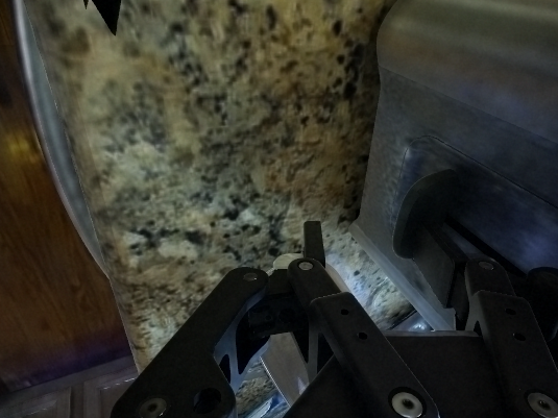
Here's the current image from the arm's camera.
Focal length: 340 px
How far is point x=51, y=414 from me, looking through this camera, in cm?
132.1cm.
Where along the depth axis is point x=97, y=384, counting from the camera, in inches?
55.4in.
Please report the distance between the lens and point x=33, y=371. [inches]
56.9in.
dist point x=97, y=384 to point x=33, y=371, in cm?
26.9cm.
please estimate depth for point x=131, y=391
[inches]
2.8in.
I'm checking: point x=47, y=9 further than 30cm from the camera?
No.
